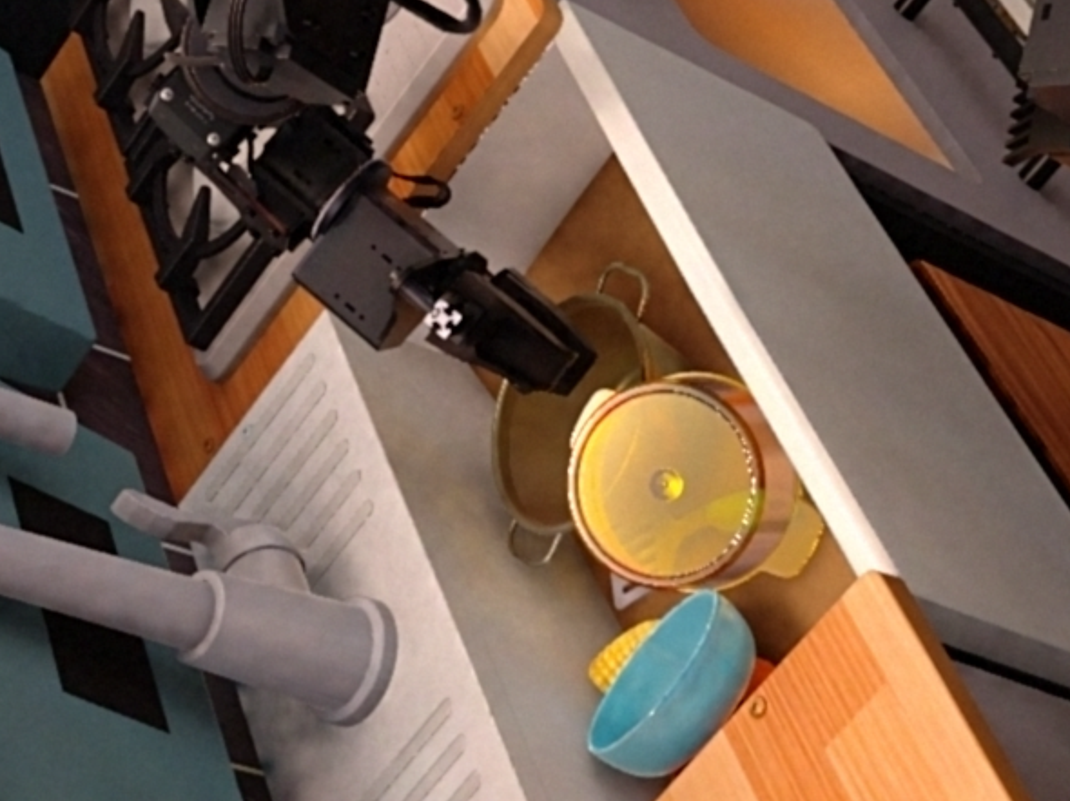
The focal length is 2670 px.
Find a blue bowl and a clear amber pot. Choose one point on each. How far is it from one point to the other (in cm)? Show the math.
Blue bowl: pixel (653, 693), depth ~ 98.9 cm
Clear amber pot: pixel (729, 481), depth ~ 93.8 cm
Difference in the image plane ~ 8.3 cm
Depth difference = 98.9 - 93.8 = 5.1 cm
Straight-line distance = sqrt(difference in the image plane**2 + depth difference**2) = sqrt(8.3**2 + 5.1**2) = 9.7 cm
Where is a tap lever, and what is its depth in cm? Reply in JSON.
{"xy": [242, 537], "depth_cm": 100.7}
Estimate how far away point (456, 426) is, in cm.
109.3
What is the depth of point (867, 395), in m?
0.928
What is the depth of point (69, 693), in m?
0.922
